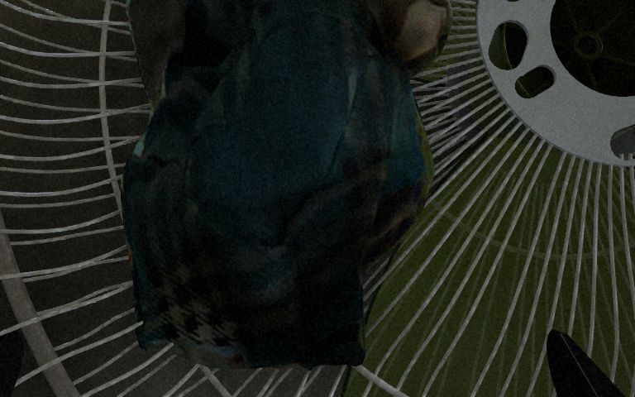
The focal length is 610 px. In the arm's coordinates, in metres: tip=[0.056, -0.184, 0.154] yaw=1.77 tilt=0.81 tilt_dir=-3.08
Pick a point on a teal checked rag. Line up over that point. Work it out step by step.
Teal checked rag: at (272, 143)
Going straight down, the gripper lands at: (265, 306)
Gap right in the image ~ 0.000 m
Gap up in the image ~ 0.045 m
Image right, in the arm's axes = (cos(yaw), sin(yaw)) = (cos(1.77), sin(1.77)) = (-0.198, 0.980)
Image up, in the arm's axes = (-sin(yaw), cos(yaw)) = (-0.980, -0.198)
Move = gap right * image right + gap up * image up = 0.000 * (-0.198, 0.980) + 0.045 * (-0.980, -0.198) = (-0.044, -0.009) m
New position = tip + move = (0.056, -0.184) + (-0.044, -0.009) = (0.012, -0.193) m
Length of the move = sqrt((-0.044)**2 + (-0.009)**2) = 0.045 m
Already lined up (within 0.02 m)? 0.045 >= 0.02, so no
